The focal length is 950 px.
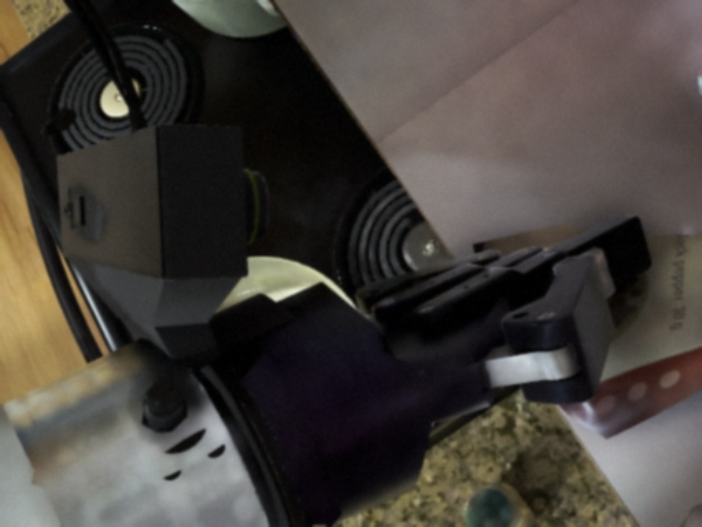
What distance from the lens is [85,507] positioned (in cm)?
23.6

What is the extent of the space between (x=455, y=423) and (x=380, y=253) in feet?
0.660

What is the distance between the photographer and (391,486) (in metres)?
0.290

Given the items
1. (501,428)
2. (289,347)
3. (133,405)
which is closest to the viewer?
(133,405)

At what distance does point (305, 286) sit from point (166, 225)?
82.5 cm

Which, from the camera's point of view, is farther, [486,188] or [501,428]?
[501,428]

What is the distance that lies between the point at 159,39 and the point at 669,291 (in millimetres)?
1009

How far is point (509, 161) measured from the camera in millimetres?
403

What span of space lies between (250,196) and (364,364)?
0.205 feet

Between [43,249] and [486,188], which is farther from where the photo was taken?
[43,249]

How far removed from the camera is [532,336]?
27.6 centimetres

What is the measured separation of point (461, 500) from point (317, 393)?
782 mm

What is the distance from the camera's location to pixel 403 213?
1052 mm

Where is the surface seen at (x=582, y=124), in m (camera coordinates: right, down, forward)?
(0.097, -0.058, 0.398)

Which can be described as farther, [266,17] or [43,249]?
[43,249]

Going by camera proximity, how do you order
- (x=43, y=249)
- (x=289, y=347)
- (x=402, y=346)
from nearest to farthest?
1. (x=289, y=347)
2. (x=402, y=346)
3. (x=43, y=249)

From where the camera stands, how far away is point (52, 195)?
3.996ft

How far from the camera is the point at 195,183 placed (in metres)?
0.225

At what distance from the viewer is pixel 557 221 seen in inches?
15.32

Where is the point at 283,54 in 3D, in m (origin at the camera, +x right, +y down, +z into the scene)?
(-0.084, -0.258, 1.177)

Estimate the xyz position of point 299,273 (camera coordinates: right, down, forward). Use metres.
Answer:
(-0.056, 0.011, 1.037)

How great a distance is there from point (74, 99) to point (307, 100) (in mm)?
344

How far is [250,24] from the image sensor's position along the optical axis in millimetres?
1136
